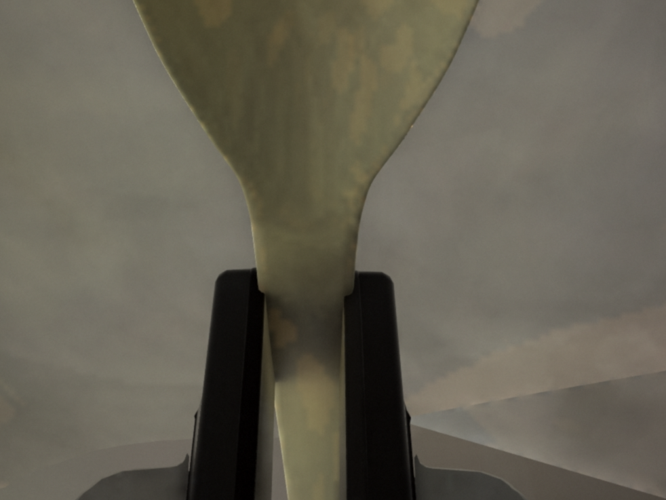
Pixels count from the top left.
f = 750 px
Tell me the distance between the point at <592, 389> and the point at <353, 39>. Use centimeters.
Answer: My estimate is 15.8 cm.
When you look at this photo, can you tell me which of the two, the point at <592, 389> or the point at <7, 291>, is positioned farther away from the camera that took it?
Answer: The point at <592, 389> is further away.
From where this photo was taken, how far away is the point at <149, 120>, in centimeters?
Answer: The point at <149, 120> sits about 14.6 cm away.
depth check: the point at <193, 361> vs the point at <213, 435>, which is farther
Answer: The point at <193, 361>, it's more distant.
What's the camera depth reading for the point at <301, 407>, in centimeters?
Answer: It's about 11.3 cm away.
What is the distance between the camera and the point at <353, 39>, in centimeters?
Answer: 7.8 cm or so.
